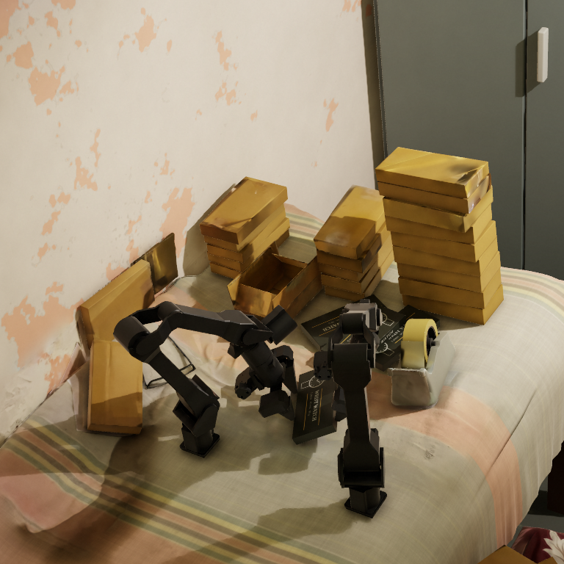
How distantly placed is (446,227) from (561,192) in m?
0.984

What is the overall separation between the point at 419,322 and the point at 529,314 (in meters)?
0.323

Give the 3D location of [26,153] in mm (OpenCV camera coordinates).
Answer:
(-509, -255, 2435)

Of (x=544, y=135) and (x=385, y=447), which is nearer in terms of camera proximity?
(x=385, y=447)

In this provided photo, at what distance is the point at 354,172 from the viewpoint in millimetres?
3733

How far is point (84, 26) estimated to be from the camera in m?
2.497

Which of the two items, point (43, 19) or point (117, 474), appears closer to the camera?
point (43, 19)

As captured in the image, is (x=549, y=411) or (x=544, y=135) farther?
(x=544, y=135)

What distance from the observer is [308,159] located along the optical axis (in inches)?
136.16

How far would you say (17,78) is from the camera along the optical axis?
2.363 m

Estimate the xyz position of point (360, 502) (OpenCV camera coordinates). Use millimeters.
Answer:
(152, 428, 2368)

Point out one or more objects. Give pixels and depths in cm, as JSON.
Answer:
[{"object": "brown cardboard box", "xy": [107, 381], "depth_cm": 266.6}, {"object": "stacked parcel", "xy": [380, 235], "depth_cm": 289.2}]

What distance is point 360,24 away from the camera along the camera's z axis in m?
3.534

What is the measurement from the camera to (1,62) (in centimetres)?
231.4

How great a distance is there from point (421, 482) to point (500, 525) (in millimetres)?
285

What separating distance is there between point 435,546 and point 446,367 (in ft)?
1.436

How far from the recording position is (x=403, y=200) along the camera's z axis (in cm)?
267.2

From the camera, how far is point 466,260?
8.794 feet
